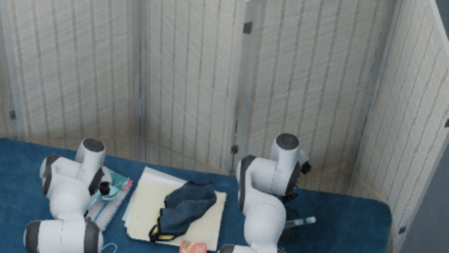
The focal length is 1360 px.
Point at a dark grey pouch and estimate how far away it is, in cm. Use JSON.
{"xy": [169, 223], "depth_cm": 443.4}
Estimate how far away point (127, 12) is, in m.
4.429
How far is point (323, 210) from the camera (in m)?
4.524
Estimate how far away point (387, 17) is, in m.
4.138
